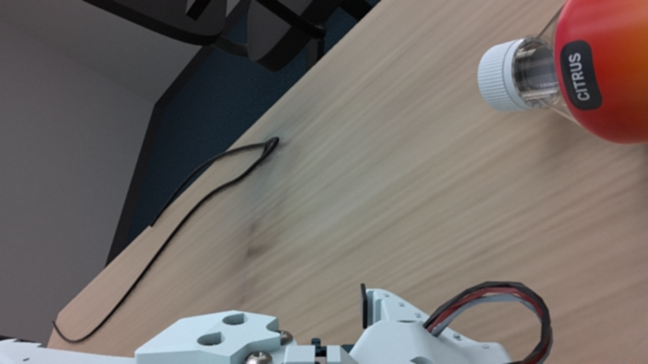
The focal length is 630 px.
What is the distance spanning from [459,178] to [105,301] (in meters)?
0.571

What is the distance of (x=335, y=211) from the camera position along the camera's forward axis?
1.402ft

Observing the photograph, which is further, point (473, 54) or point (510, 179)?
point (473, 54)

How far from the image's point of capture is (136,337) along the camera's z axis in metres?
0.627

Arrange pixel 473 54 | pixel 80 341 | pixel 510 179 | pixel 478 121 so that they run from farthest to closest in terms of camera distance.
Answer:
pixel 80 341
pixel 473 54
pixel 478 121
pixel 510 179

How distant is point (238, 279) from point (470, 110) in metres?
0.239

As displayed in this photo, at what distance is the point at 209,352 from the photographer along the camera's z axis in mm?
115

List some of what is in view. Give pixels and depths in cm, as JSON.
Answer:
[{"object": "black cable", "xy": [259, 160], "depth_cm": 56.5}]

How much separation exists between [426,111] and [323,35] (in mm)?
994

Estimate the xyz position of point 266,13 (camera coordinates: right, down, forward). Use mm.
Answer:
(-147, -427, 1588)

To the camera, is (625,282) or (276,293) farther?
(276,293)

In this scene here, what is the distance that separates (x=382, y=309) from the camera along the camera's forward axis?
0.595 ft

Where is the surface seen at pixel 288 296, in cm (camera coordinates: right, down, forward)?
(-2.4, 7.8, 42.6)

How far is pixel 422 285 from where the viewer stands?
323 millimetres

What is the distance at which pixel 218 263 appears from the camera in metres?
0.547

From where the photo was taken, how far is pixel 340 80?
1.692 feet

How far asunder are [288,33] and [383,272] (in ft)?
3.652

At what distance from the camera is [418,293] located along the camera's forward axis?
0.323m
